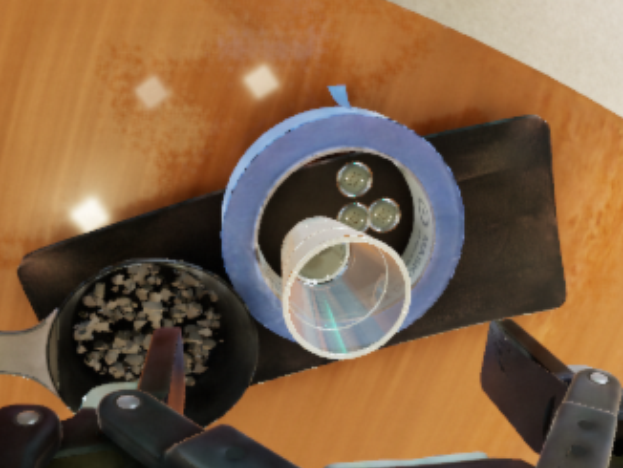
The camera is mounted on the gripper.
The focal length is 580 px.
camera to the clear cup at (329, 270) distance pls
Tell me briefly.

About 28 cm from the camera.

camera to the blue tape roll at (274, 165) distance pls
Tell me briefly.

Maybe 23 cm.

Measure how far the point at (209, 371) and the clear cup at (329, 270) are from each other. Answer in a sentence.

I'd say 8 cm.

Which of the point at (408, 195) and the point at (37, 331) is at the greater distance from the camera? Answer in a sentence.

The point at (408, 195), it's more distant.

